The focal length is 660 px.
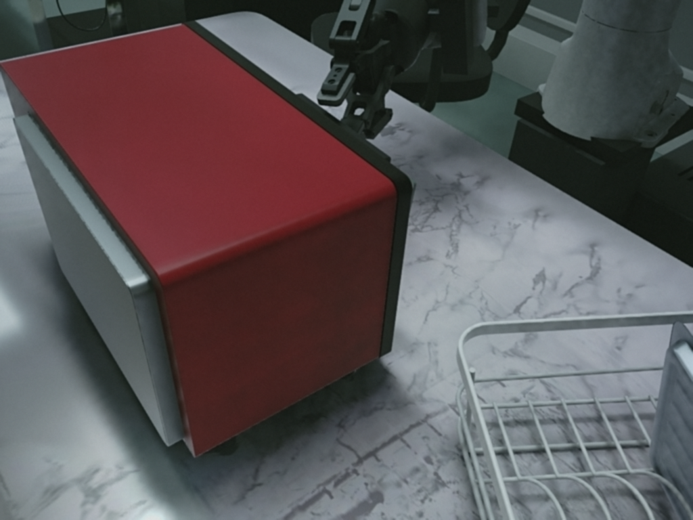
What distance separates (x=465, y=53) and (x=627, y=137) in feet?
1.088

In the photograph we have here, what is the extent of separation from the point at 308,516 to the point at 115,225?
0.236 m

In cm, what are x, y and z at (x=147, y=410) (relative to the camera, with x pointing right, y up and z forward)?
(-14.6, -11.1, 48.3)

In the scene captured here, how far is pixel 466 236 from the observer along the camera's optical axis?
2.326ft

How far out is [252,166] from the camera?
440 millimetres

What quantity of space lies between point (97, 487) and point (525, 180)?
580mm

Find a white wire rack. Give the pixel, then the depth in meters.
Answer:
(551, 326), 0.478 meters

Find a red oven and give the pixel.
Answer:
(200,240)

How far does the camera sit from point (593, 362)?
581 millimetres

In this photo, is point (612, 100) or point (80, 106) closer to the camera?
point (80, 106)

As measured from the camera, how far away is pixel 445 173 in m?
0.803

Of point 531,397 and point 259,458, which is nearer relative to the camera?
point 259,458

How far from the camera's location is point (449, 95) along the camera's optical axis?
162.9cm

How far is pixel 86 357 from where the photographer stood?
55.2cm

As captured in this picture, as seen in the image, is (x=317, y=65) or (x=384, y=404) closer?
(x=384, y=404)

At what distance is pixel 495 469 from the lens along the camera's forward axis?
0.380 m

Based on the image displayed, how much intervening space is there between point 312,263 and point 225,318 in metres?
0.065

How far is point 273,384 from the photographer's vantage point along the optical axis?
0.471m

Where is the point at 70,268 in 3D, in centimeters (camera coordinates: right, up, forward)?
(-22.8, -0.7, 54.4)
